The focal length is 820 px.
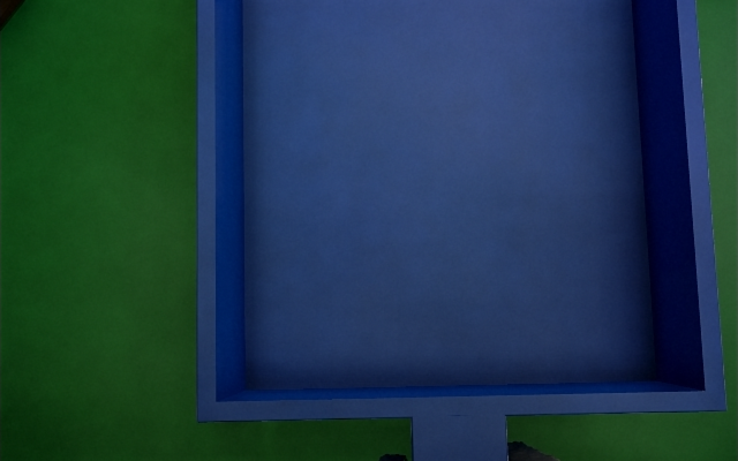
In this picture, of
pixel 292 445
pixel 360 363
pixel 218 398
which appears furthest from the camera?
pixel 292 445

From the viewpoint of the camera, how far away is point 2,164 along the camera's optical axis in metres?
0.191

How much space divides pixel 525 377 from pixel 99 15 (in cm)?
13.0

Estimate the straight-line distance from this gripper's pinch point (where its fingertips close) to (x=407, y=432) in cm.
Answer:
4.2

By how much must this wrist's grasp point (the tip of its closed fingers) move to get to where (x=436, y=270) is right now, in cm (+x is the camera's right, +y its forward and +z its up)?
(-0.2, 0.8, 3.6)

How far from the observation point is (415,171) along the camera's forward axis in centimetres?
14.8

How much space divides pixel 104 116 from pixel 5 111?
24mm

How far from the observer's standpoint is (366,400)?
121 millimetres

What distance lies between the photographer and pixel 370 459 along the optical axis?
7.06 inches

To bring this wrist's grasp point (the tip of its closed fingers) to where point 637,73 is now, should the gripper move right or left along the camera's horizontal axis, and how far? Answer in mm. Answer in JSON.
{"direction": "right", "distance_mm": 34}

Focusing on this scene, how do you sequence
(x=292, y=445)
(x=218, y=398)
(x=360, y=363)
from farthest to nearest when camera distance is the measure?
(x=292, y=445) > (x=360, y=363) > (x=218, y=398)

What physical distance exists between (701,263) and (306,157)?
2.73 inches

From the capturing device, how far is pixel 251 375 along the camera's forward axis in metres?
0.145

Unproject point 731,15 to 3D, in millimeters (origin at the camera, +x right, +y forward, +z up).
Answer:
(83, 186, 49)

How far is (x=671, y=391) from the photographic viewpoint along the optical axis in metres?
0.120

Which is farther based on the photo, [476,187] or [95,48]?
[95,48]

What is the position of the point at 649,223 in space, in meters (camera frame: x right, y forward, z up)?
(0.049, 0.143, 0.001)

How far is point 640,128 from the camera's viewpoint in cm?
14.7

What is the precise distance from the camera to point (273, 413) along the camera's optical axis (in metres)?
0.121

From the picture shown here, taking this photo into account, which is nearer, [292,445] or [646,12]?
[646,12]

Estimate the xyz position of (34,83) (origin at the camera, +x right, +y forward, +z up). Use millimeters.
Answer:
(-79, 193, 35)

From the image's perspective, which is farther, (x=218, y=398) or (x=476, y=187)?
(x=476, y=187)

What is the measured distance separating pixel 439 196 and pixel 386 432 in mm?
61

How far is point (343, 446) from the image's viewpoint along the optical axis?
7.09 inches

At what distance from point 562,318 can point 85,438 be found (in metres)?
0.110

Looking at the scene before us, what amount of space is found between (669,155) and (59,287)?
0.440ft
